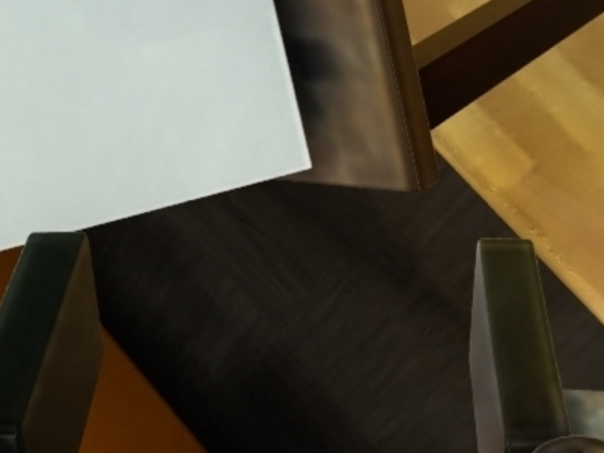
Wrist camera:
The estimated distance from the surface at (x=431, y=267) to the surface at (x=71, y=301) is 155.6 cm.
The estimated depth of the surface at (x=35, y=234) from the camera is 15.9 cm.
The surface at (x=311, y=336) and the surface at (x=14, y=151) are 159.5 cm apart.
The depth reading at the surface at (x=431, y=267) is 169.4 cm.
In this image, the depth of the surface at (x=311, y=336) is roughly 193.4 cm.
